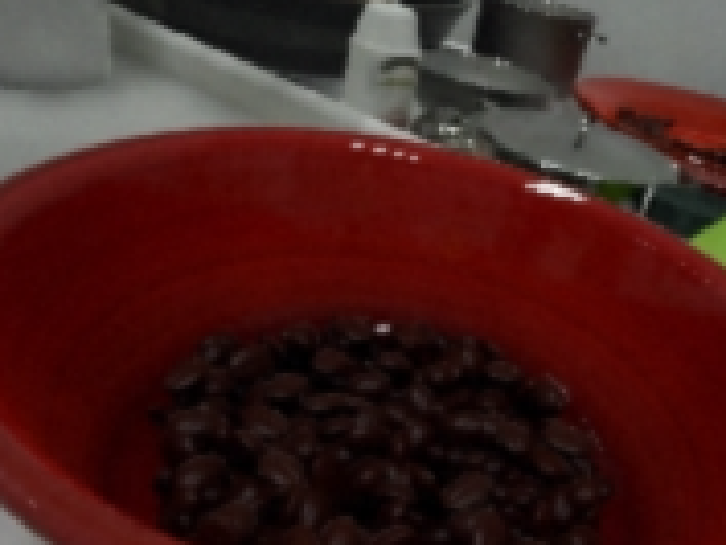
Is the distance from the camera to the red bowl at [10, 346] smaller than the distance from the camera to the surface at [145, 206]?
Answer:
Yes
Is the distance from the camera to the surface at [18, 100] smaller than the distance from the camera to the surface at [133, 485]?
Answer:
No
Is the distance from the camera to the surface at [428, 317] smaller than the distance from the camera to the surface at [141, 456]?
Answer:
No
How far from the surface at [141, 456] is the surface at [428, 317]? In inches, please. Roughly is fine.
Answer:
Roughly 4 in
How far does the camera sit from the surface at [112, 223]? In inches, please. Roughly is fine.
Answer:
Roughly 7 in
What is the depth value of the surface at [580, 317]? In inches, please. Roughly is fine.
Answer:
Roughly 8 in
I need the actual distance from the red bowl at [10, 346] to the surface at [580, 317], not the on-screen one. In inches, please. Roughly is fine.
Answer:
Roughly 5 in
